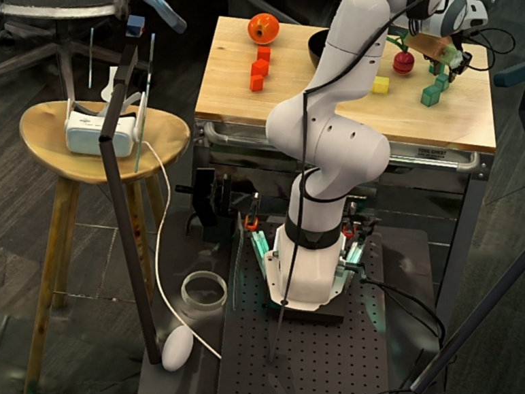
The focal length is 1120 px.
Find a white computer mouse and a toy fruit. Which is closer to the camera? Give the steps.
White computer mouse: at (175, 344), depth ≈ 223.7 cm
Toy fruit: at (264, 27), depth ≈ 286.3 cm
Compare the depths: 223.7 < 286.3
Answer: white computer mouse
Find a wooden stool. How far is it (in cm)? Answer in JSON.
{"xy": [66, 163], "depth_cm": 269.5}
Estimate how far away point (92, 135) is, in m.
2.67
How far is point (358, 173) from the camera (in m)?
2.16
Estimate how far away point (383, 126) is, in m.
2.66
